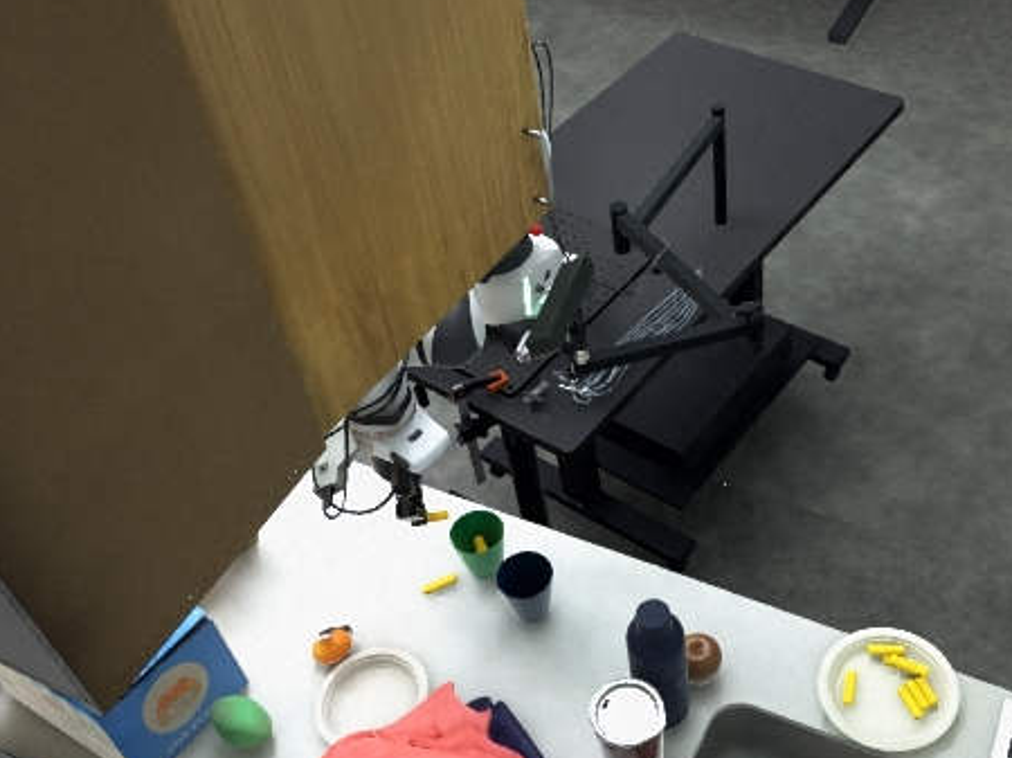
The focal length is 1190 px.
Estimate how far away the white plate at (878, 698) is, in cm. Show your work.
Physical size ≈ 18.0 cm
Opposite edges: (819, 689), (959, 689)
Size in pixels = 959 − 819 = 140 px
Depth = focal length × physical size ÷ size in pixels = 1190 × 18.0 ÷ 140 = 153.0 cm
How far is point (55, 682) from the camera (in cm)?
106.1
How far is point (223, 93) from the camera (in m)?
1.00
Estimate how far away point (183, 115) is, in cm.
95.7
